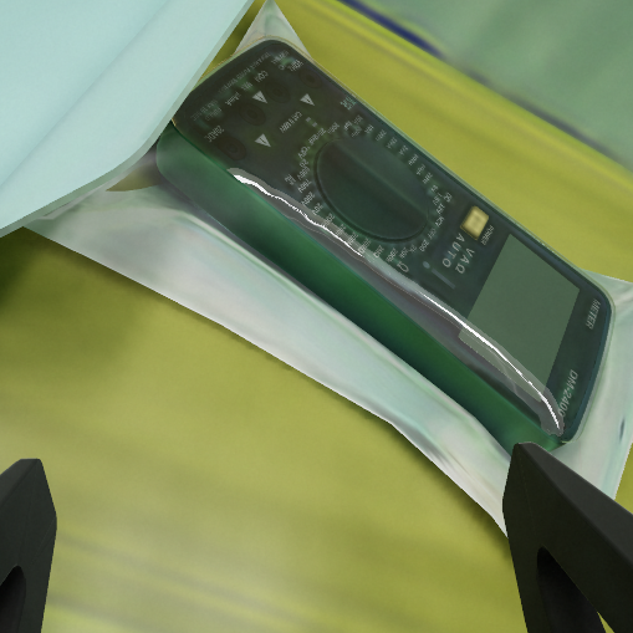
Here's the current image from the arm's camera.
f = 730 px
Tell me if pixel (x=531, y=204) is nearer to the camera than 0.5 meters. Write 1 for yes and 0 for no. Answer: 1
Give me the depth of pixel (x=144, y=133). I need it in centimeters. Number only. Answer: 14
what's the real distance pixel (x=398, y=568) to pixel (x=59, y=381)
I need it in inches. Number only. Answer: 4
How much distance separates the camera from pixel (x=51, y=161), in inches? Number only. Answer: 6
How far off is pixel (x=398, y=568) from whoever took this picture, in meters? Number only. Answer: 0.22
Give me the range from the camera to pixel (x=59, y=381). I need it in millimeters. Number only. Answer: 197
